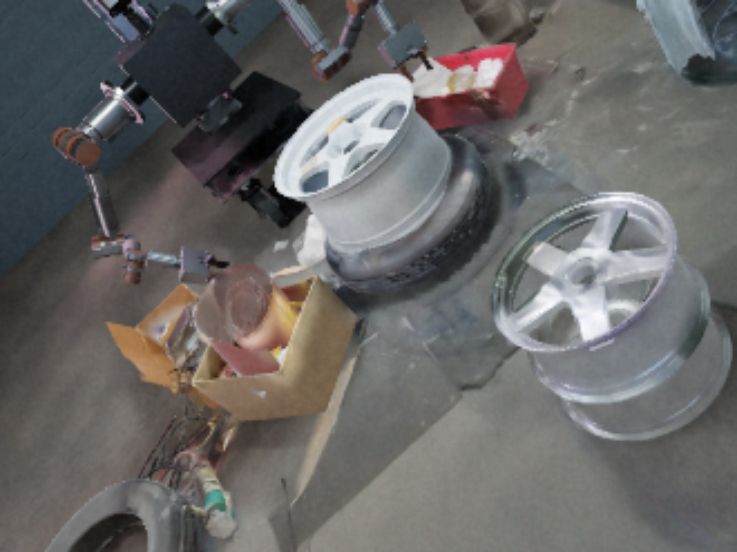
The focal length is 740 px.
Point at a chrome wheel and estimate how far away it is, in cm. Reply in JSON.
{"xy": [635, 242], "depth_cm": 153.9}
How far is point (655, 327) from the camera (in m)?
1.319
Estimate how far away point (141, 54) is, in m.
2.376
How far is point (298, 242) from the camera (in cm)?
271.8
